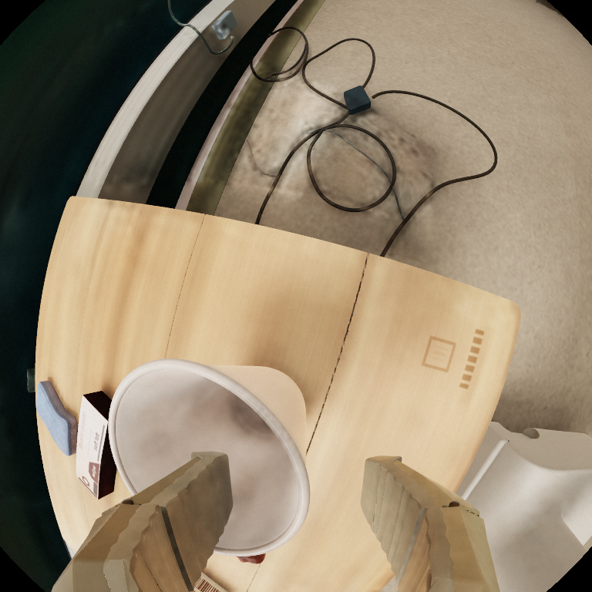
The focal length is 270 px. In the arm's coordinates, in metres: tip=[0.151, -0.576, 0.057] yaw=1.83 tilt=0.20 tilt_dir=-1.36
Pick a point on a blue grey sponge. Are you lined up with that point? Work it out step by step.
Blue grey sponge: at (48, 398)
Spot straight below the gripper: (299, 469)
Offset right in the image ≈ -0.389 m
Offset up in the image ≈ -0.056 m, after correcting for the viewing angle (in raw pixels, the point is above the landing spot)
Image right, in the arm's axes = (cos(yaw), sin(yaw)) = (cos(1.83), sin(1.83)) = (-0.256, 0.967)
Image up, in the arm's axes = (-sin(yaw), cos(yaw)) = (-0.967, -0.256)
Move = offset right × image right + offset up × image up = -0.389 × (-0.256, 0.967) + (-0.056) × (-0.967, -0.256) = (0.154, -0.362) m
New position = tip + move = (0.151, -0.576) + (0.154, -0.362) = (0.305, -0.938) m
Distance to move = √(0.154² + (-0.362)²) = 0.393 m
Lined up (within 0.02 m)? 0.393 ≥ 0.02, so no
